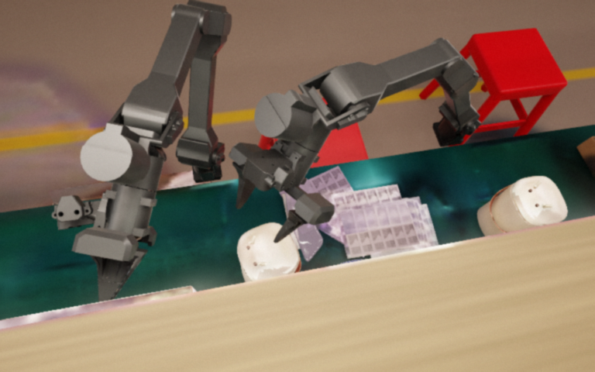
<question>Ranking the point at (490, 41) and the label sheets at (383, 220) by distance from the camera, which comes out farther?</question>
<answer>the point at (490, 41)</answer>
<question>Of the point at (122, 258) and the red stool at (507, 56), which sits deeper in the scene?</question>
<answer>the red stool at (507, 56)</answer>
<question>How far back from the lens is the point at (371, 235)?</question>
<answer>90.2 centimetres</answer>
<question>how far away is the point at (528, 37) from the camera in this shot</question>
<answer>162.7 centimetres</answer>
<question>depth of the point at (507, 34)</question>
<answer>162.3 centimetres</answer>
<question>I'm wondering how far the label sheets at (383, 220) is from the red stool at (507, 56).</question>
<answer>108.3 centimetres</answer>
